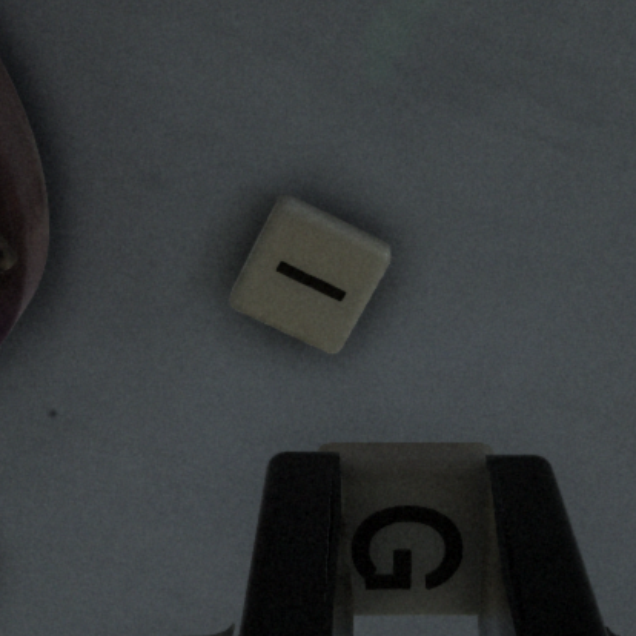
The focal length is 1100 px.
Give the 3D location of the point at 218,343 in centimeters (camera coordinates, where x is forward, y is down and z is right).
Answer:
(17.7, 0.4, -1.6)

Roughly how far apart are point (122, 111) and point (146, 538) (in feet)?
0.245

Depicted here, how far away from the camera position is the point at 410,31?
6.18 inches

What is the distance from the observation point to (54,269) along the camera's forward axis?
0.173 m

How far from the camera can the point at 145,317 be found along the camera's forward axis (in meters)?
0.176

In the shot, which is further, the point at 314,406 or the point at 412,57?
the point at 314,406

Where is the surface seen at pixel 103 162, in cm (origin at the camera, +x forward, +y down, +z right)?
(16.6, -2.3, -3.2)

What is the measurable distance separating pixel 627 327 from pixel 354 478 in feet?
0.255

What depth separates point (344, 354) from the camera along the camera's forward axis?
0.177 m

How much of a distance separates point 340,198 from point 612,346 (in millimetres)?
50

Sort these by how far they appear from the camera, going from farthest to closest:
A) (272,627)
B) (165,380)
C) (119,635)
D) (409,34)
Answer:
(119,635)
(165,380)
(409,34)
(272,627)

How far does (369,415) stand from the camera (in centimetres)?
18.1

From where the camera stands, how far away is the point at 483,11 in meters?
0.155

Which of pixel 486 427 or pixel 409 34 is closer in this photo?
pixel 409 34

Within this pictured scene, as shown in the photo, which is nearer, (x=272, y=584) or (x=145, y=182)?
(x=272, y=584)

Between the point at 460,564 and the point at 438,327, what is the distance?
0.209 ft

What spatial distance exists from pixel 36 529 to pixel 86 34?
8.6 centimetres

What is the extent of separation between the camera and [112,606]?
19.8 centimetres

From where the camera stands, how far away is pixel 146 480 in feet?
0.616

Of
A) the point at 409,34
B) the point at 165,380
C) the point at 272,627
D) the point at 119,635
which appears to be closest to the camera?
the point at 272,627

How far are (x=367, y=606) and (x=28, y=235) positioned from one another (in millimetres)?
72

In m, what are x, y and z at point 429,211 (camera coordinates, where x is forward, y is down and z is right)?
(0.167, -0.016, 0.017)

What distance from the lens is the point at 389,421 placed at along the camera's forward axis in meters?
0.182
